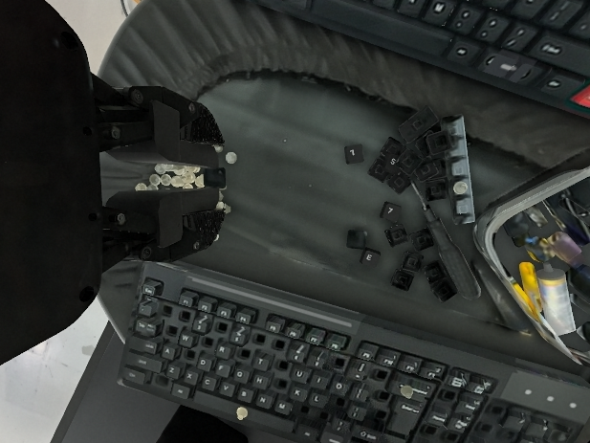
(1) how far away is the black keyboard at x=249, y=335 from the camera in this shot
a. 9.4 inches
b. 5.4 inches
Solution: a.
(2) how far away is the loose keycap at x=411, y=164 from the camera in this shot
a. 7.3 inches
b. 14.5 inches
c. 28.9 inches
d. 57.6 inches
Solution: a.
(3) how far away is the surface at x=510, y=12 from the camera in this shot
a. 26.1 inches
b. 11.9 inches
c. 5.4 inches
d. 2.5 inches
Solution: c.
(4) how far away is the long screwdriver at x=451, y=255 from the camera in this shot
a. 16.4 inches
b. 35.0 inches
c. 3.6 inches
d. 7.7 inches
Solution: d.
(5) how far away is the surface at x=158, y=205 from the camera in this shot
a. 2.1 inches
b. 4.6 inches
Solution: b.
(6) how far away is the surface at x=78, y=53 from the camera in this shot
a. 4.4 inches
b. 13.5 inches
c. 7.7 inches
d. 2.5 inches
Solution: d.
